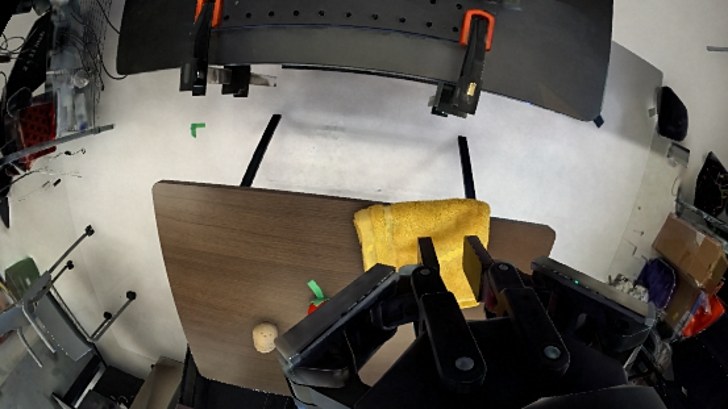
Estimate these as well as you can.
end effector centering move for the beige potato: 23.6 cm to the left and 23.8 cm down
point (149,34) offset from gripper (L/R): 31.2 cm to the left
fingertip distance (point (396,339)): 36.2 cm
gripper lateral delta to point (537,246): 19.5 cm to the right
point (149,34) depth along approach from the fingertips: 13.2 cm
